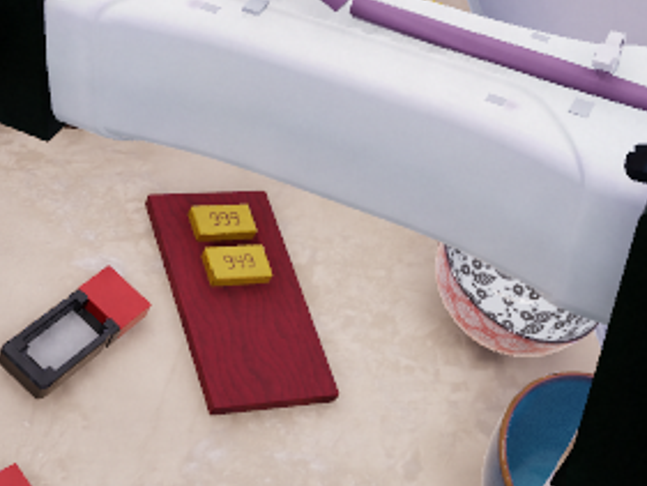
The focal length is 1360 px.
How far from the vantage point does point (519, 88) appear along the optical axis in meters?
0.354

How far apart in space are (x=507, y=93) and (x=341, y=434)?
492mm

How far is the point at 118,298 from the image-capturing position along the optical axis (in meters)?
0.799

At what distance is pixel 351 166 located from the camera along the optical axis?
0.378m

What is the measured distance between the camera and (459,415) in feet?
2.831

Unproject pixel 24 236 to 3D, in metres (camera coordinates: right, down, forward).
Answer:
(-0.182, -0.004, 0.817)

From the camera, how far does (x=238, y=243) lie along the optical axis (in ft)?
2.834

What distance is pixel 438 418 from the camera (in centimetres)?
85.5

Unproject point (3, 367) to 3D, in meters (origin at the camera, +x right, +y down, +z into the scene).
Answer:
(-0.180, 0.070, 0.756)

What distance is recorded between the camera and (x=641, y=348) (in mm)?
339

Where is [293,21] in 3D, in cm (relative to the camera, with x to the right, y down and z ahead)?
(-0.8, -6.1, 37.4)

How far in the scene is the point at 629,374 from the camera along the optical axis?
346 mm

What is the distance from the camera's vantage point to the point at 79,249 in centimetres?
82.7
